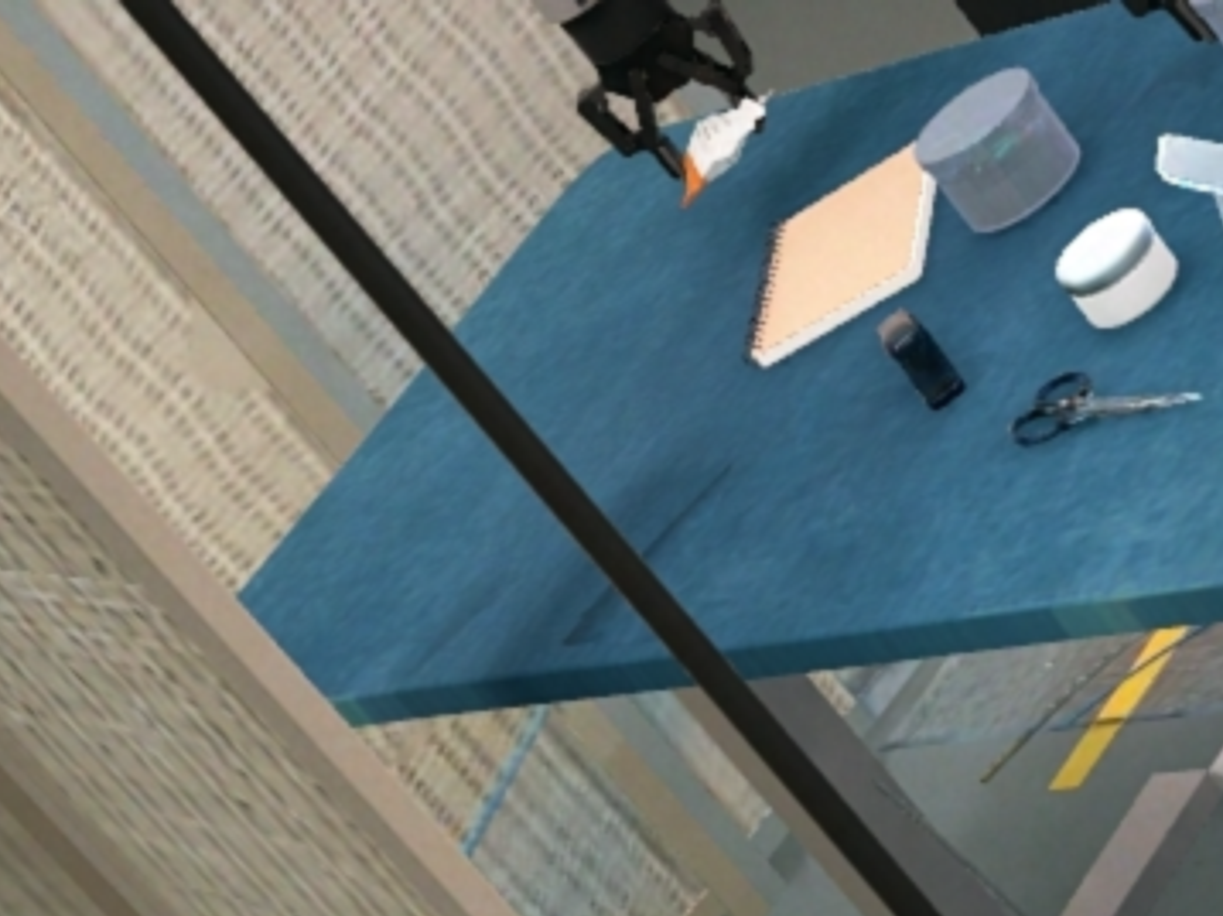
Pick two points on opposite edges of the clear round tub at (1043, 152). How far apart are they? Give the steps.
Real span ≈ 9.4 cm
Opposite edges: (960, 212), (1066, 129)
Span in pixels = √((1066 - 960)² + (212 - 129)²) = 135 px
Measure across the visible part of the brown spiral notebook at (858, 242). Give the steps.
Real span ≈ 15.8 cm
Opposite edges: (752, 304), (931, 200)
Span in pixels = √((931 - 752)² + (304 - 200)²) = 207 px
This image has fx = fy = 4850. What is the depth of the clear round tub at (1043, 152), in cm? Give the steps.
Depth = focal length · real span / span in pixels = 4850 · 9.4 / 135 = 337.7 cm
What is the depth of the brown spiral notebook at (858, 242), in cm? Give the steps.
Depth = focal length · real span / span in pixels = 4850 · 15.8 / 207 = 370.2 cm
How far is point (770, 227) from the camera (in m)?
3.667
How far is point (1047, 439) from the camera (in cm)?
310.3
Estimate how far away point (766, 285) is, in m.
3.613
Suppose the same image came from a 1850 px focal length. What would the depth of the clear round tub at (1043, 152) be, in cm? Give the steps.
Depth = focal length · real span / span in pixels = 1850 · 9.4 / 135 = 128.8 cm
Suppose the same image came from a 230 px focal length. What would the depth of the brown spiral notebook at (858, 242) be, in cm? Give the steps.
Depth = focal length · real span / span in pixels = 230 · 15.8 / 207 = 17.6 cm
